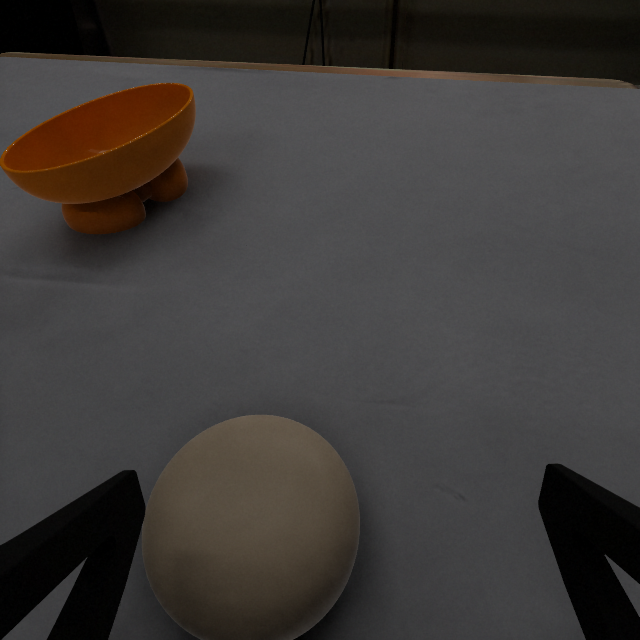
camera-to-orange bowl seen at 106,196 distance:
0.26 m.
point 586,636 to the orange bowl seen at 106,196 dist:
0.29 m.
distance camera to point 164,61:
0.57 m.
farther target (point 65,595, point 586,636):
Point 65,595.
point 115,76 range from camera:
0.47 m.
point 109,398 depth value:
0.20 m.
